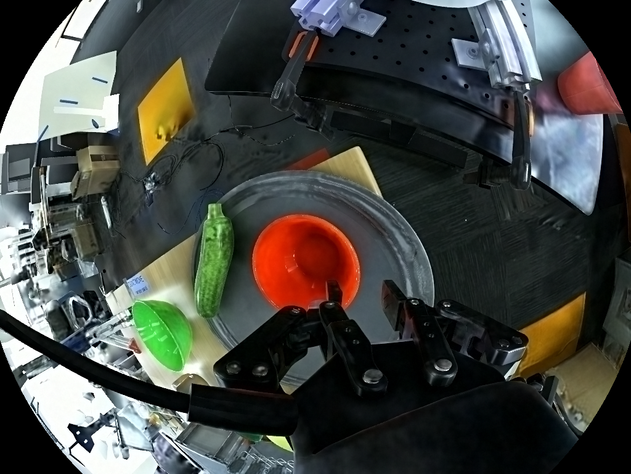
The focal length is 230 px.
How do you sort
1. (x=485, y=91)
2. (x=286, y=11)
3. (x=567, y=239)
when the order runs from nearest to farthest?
(x=485, y=91) → (x=286, y=11) → (x=567, y=239)

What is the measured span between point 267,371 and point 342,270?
0.188 m

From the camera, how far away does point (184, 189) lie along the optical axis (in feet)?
4.166

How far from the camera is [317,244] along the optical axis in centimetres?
26.1

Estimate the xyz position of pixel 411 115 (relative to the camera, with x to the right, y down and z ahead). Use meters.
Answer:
(0.101, -0.127, 0.203)

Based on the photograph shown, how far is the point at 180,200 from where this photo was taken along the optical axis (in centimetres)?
130.0

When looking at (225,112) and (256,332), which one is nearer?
(256,332)

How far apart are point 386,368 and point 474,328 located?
56 mm

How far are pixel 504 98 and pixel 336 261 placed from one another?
0.273 m

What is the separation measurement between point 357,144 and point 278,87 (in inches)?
31.90

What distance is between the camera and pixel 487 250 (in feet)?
2.769

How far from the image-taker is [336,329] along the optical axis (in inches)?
3.49

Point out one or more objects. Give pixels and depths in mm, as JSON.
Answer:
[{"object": "large zucchini", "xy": [213, 249], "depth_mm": 263}, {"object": "grey dish rack", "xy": [239, 460], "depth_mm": 351}, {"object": "green bowl", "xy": [174, 349], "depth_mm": 383}]

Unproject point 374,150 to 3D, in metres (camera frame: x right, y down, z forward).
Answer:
(0.253, -0.372, 0.914)

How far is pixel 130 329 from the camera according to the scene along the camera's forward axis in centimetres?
51.2

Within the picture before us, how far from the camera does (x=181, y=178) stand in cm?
126.2

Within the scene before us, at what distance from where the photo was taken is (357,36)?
0.185m

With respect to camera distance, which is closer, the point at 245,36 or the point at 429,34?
the point at 429,34
